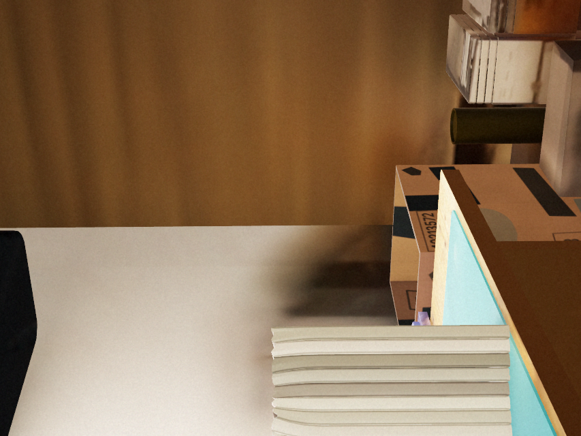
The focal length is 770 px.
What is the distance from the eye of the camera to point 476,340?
20.69 inches

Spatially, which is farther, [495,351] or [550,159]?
[550,159]

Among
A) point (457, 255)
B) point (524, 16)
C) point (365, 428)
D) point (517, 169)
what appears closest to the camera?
point (365, 428)

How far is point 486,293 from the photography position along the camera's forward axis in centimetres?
59.0

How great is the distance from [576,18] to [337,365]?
27.46 inches

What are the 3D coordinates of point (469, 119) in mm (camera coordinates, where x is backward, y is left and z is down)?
(-1157, -271, -149)

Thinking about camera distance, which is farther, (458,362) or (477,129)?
(477,129)

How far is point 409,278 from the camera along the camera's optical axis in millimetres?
1217

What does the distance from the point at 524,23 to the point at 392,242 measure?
1.229 feet

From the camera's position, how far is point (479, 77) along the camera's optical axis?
3.428ft

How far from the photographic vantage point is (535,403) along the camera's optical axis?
0.466 metres

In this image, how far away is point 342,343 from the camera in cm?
52.6

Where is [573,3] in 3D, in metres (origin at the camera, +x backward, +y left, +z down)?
(-1.001, -0.371, -0.282)

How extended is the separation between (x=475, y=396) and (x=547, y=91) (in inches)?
25.11

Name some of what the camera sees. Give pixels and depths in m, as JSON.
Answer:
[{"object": "screen packet", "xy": [401, 330], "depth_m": 0.526}, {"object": "teal work mat", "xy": [472, 298], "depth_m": 0.641}]

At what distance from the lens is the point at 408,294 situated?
3.881ft

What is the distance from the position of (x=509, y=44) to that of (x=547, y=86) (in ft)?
0.268

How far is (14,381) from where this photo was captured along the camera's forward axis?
8.7cm
